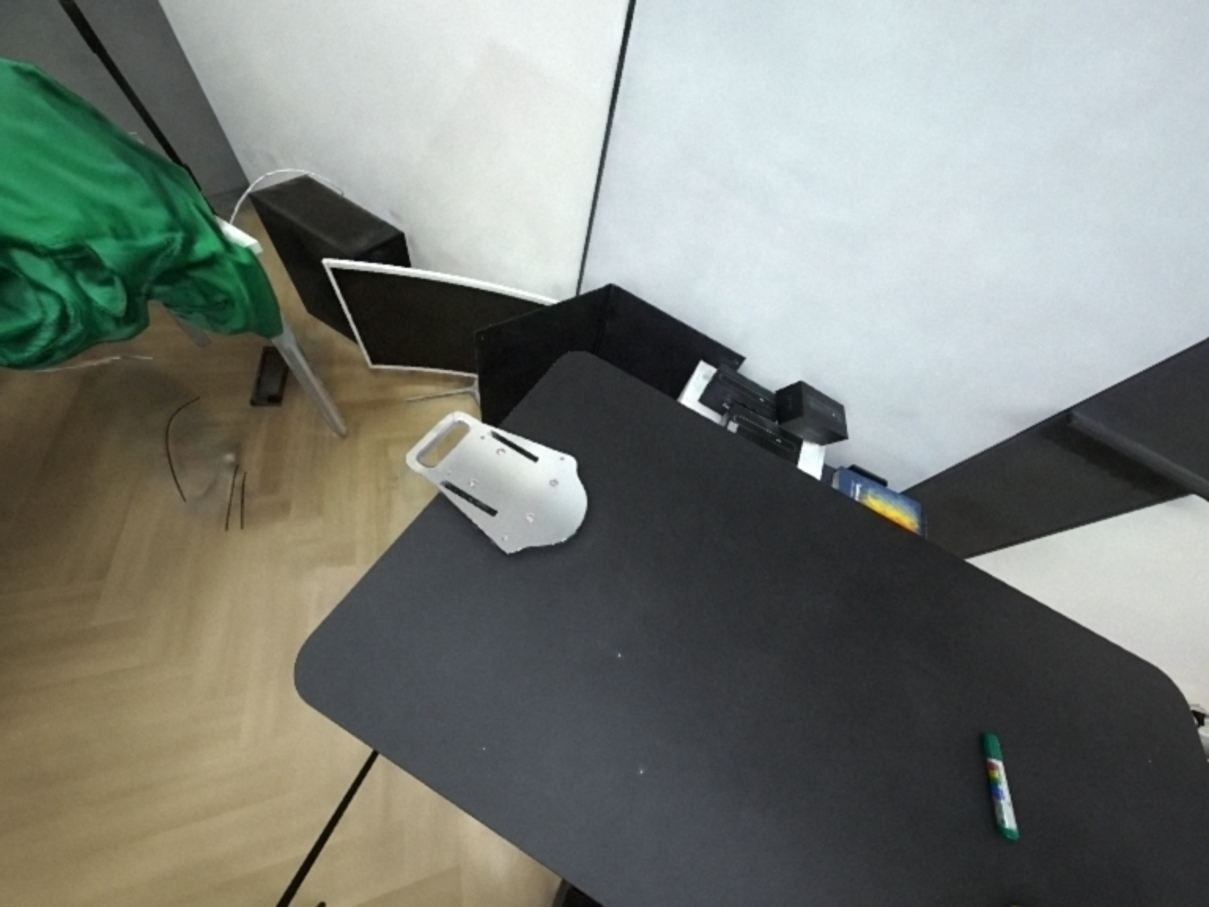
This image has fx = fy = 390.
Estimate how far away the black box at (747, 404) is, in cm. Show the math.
Physical span ~ 20.1 cm
Opposite edges: (708, 381), (775, 420)
Apparent span = sqrt((775 - 708)**2 + (420 - 381)**2) = 78 px
Depth = focal length * physical span / apparent span = 390 * 20.1 / 78 = 100.5 cm
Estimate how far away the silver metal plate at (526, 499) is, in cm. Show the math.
Physical span ~ 28.6 cm
Opposite edges: (442, 420), (572, 536)
Apparent span = sqrt((572 - 442)**2 + (536 - 420)**2) = 174 px
Depth = focal length * physical span / apparent span = 390 * 28.6 / 174 = 64.1 cm
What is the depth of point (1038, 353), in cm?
80.8
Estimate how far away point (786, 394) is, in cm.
102.4
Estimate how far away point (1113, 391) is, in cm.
78.9
